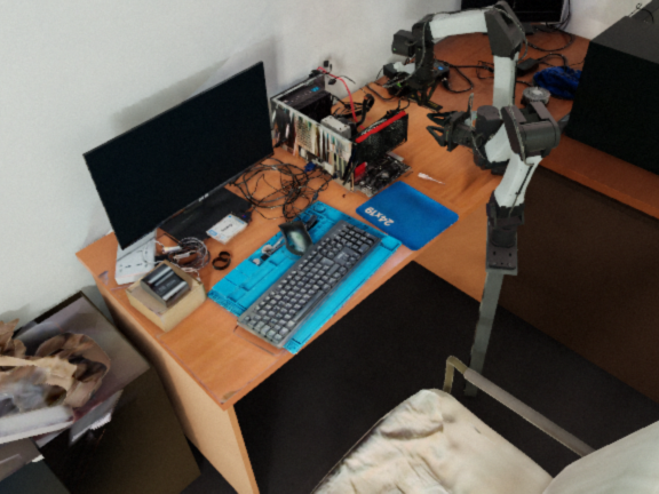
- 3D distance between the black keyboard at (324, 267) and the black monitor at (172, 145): 49 cm
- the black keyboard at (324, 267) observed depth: 159 cm
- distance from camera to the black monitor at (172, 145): 154 cm
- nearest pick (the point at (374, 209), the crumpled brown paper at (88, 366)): The crumpled brown paper at (88, 366)
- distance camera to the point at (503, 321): 239 cm
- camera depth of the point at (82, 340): 163 cm
